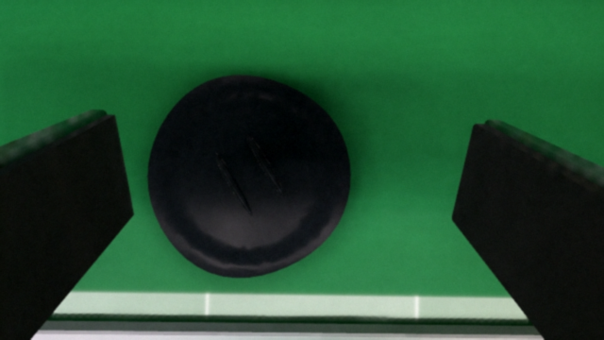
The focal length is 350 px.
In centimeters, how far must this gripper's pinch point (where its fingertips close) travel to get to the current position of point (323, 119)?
5.7

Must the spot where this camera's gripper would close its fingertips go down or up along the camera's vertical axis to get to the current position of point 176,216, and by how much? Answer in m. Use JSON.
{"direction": "down", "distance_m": 0.019}

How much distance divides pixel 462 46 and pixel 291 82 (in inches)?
3.05

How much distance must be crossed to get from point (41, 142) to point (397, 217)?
0.126m

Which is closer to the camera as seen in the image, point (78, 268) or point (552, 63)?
point (78, 268)

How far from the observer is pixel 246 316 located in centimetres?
14.6

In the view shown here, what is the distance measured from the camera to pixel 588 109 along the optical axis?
0.154 m

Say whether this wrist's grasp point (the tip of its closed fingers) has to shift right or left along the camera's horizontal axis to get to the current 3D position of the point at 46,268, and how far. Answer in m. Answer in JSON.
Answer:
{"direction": "left", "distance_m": 0.044}

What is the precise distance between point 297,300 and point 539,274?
0.102m

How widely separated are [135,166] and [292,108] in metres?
0.071

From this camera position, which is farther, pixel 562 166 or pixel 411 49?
pixel 411 49

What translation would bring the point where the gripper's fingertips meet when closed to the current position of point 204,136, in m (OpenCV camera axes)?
(-0.039, -0.014, 0.050)

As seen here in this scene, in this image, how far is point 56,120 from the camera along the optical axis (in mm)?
146

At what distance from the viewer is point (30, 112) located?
0.146 metres

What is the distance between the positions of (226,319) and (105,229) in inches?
3.26

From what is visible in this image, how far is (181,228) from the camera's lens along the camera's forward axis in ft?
0.460

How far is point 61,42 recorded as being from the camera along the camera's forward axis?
0.483 feet

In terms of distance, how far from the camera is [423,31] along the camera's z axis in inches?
6.00

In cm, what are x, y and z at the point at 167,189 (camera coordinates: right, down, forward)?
(-5.5, 0.8, 14.1)

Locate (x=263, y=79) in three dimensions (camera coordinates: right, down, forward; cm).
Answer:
(-1.6, -3.7, 14.3)

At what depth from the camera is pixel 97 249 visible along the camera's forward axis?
78mm

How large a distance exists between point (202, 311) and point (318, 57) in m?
0.119

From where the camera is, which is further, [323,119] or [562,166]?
[323,119]

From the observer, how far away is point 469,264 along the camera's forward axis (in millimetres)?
150

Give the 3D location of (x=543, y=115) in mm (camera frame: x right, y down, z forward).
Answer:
(106, -24, 153)
